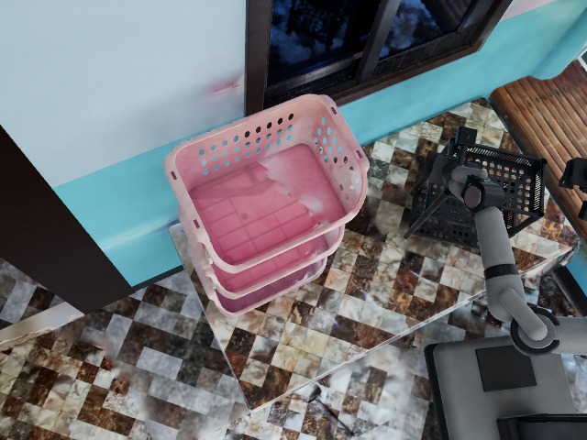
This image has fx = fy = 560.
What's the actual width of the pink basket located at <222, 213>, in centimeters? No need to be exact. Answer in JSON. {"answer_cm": 35}
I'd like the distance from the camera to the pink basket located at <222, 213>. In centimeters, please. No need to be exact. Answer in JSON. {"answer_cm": 119}
